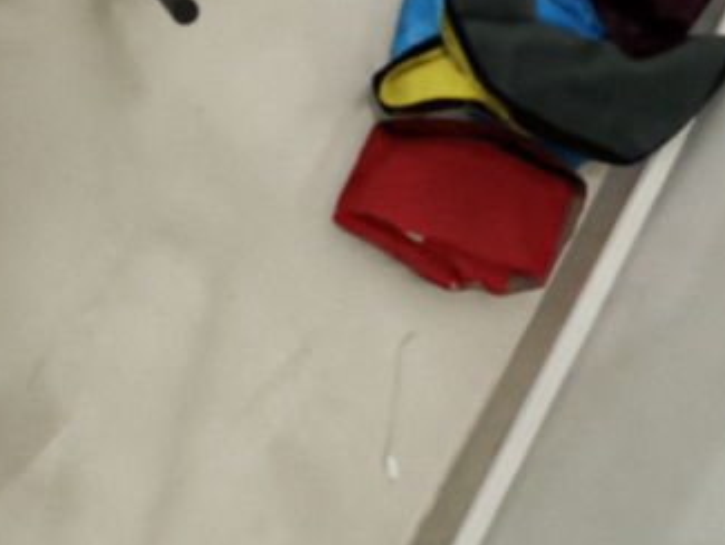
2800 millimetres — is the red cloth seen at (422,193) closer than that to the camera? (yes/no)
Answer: Yes.
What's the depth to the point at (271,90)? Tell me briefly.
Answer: Roughly 1159 millimetres from the viewpoint.
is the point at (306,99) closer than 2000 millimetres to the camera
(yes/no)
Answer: Yes.
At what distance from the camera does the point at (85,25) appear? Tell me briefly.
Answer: Depth: 1129 millimetres.
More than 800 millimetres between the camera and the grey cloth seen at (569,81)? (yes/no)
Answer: Yes.
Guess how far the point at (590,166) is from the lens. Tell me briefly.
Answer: The depth is 1221 millimetres.
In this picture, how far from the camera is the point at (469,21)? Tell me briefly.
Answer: The camera is 1102 millimetres from the point at (469,21).
